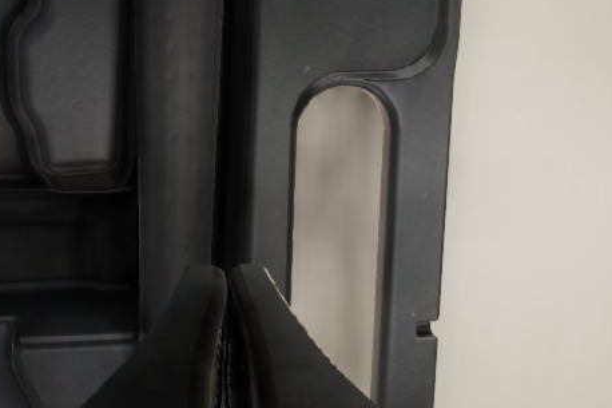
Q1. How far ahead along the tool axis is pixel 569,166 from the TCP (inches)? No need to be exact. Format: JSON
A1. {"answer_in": 3}

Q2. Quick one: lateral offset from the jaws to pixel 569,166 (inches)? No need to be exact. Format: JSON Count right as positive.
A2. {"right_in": 4}

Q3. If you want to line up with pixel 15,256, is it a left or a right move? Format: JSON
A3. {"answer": "left"}

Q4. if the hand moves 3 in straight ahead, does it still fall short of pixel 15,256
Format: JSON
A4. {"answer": false}

